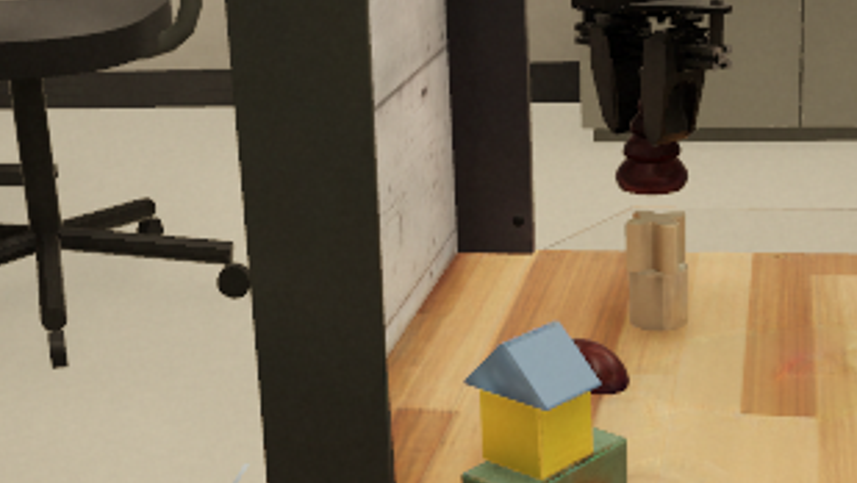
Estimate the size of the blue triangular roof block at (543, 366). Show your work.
True span ≈ 3.6 cm
Edges: (490, 394), (579, 349)
Apparent span = sqrt((579 - 490)^2 + (394 - 349)^2) = 100 px
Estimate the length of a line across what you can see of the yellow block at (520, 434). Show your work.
True span ≈ 4.0 cm
Edges: (482, 433), (593, 436)
Apparent span = sqrt((593 - 482)^2 + (436 - 433)^2) = 111 px
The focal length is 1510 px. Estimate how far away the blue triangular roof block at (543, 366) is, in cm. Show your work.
Depth = focal length * true span / apparent span = 1510 * 3.6 / 100 = 54.4 cm
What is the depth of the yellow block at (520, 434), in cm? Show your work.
Depth = focal length * true span / apparent span = 1510 * 4.0 / 111 = 54.4 cm
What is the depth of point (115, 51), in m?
2.212
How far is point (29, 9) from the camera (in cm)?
248.1
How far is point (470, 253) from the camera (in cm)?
88.0
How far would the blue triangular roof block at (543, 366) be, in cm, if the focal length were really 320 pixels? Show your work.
Depth = focal length * true span / apparent span = 320 * 3.6 / 100 = 11.5 cm
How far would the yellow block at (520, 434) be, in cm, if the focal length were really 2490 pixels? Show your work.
Depth = focal length * true span / apparent span = 2490 * 4.0 / 111 = 89.7 cm
